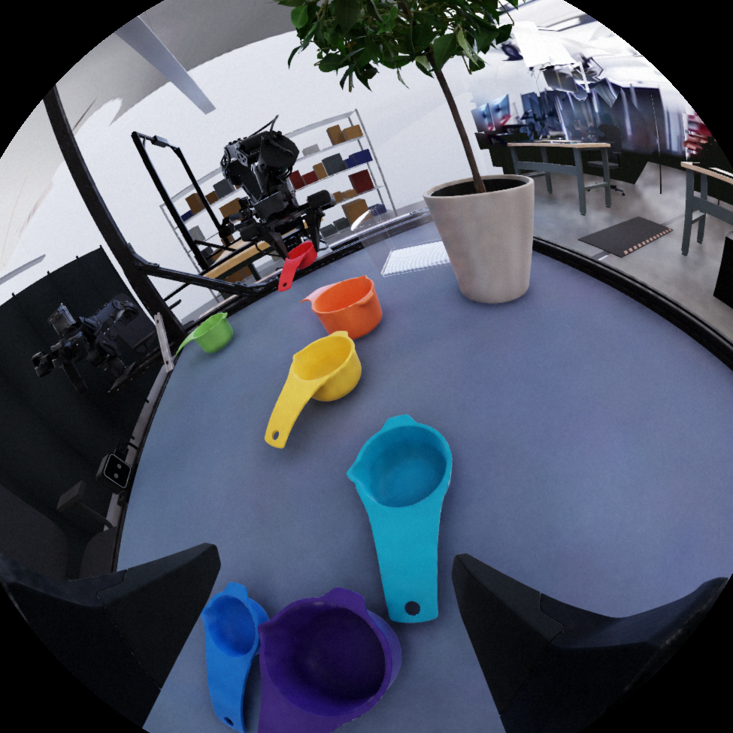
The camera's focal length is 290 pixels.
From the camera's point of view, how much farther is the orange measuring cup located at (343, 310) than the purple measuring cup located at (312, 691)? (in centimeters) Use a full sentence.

Taking the purple measuring cup located at (312, 691) as the reference, the orange measuring cup located at (343, 310) is farther away by 24.4 centimeters.

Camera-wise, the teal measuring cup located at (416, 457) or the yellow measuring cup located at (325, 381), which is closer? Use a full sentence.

Depth-wise, of the teal measuring cup located at (416, 457) and the yellow measuring cup located at (325, 381), the nearer is the teal measuring cup.

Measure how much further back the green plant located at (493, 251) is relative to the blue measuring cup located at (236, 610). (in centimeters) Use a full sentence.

The distance from the camera to the green plant located at (493, 251) exceeds that to the blue measuring cup located at (236, 610) by 11.8 centimeters.

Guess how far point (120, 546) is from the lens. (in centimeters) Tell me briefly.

The camera's distance to point (120, 546) comes out to 22.7 centimeters.

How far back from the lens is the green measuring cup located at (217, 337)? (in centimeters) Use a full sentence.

The green measuring cup located at (217, 337) lies at roughly 49.3 centimeters from the camera.

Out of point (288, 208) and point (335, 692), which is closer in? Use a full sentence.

In this photo, of point (288, 208) and point (335, 692), the one closer to the camera is point (335, 692).

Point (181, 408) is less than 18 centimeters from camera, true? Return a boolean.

False

